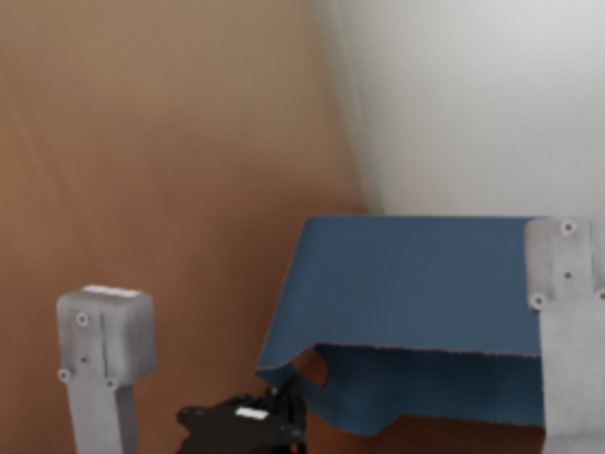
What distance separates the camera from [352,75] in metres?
0.902

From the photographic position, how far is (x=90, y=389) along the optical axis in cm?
53.8

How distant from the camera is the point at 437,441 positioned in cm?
79.3

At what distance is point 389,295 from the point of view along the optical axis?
25.55 inches

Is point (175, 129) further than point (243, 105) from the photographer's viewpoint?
No

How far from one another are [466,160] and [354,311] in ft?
0.887

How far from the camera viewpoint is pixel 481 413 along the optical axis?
2.504 ft

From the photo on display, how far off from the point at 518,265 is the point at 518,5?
0.236 m

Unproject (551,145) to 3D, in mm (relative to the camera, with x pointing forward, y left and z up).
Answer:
(818, -193, 64)

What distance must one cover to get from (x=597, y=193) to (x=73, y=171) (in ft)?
1.300

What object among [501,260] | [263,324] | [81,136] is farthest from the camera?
[263,324]

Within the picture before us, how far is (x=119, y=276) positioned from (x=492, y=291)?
0.843 ft

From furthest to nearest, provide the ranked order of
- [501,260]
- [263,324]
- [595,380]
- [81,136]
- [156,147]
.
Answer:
[263,324]
[156,147]
[81,136]
[501,260]
[595,380]

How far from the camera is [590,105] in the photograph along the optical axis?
77.7cm

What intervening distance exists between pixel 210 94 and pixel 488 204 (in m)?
0.263

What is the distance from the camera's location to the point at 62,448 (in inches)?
27.95

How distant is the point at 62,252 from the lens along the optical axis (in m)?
0.686

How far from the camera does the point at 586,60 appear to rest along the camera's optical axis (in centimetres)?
75.8

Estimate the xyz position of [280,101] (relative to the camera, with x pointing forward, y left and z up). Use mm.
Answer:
(832, 17, 97)

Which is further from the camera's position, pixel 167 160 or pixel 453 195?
pixel 453 195

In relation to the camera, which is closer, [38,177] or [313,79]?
[38,177]

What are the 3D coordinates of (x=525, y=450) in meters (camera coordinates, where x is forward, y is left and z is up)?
(0.763, -0.161, -0.162)
